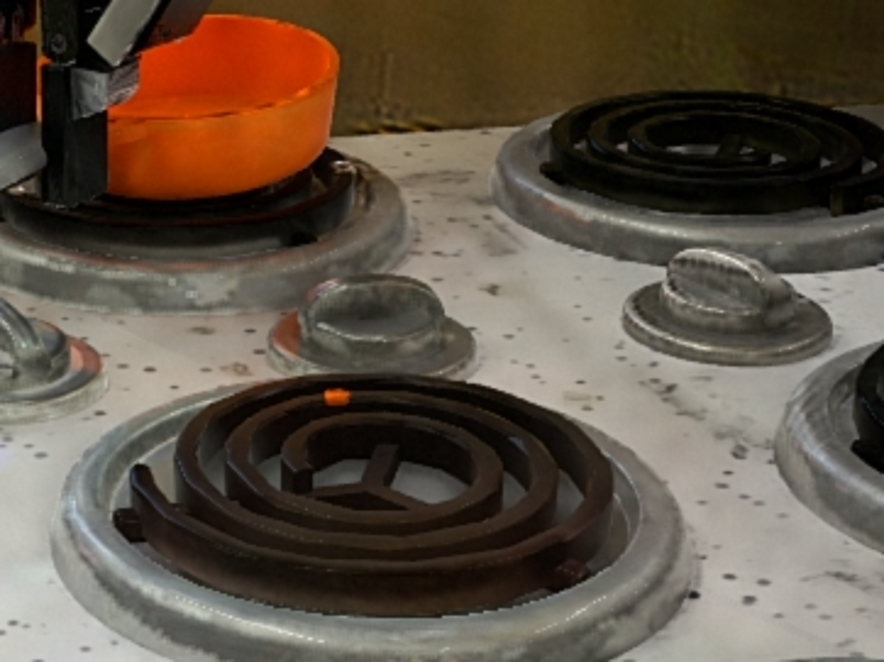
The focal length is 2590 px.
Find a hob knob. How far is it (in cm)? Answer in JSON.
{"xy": [406, 321], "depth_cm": 64.9}
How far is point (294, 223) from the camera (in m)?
0.71
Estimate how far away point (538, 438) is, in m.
0.58
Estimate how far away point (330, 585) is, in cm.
50.6
